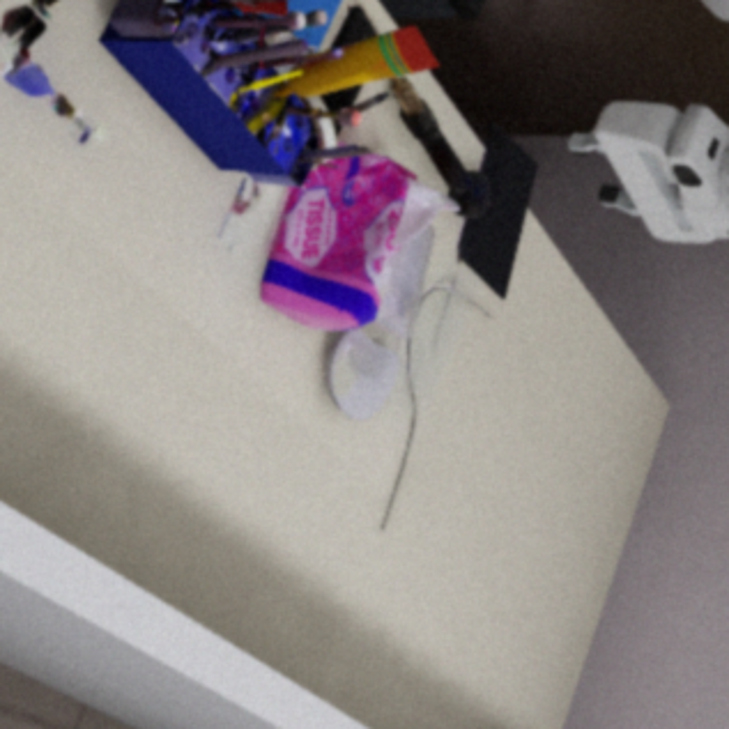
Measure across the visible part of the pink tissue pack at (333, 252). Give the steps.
Physical size ≈ 20.5 cm
Edges: (286, 314), (401, 165)
Size in the image = √((401 − 286)² + (314 − 165)²) = 188 px
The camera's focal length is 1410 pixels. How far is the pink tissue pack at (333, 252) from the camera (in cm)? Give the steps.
Distance from the camera = focal length × physical size ÷ size in the image = 1410 × 20.5 ÷ 188 = 153.8 cm
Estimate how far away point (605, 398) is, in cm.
222.8
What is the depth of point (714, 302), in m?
2.492
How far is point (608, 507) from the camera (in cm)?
227.6
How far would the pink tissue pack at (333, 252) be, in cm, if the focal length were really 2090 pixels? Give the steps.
Distance from the camera = focal length × physical size ÷ size in the image = 2090 × 20.5 ÷ 188 = 227.9 cm
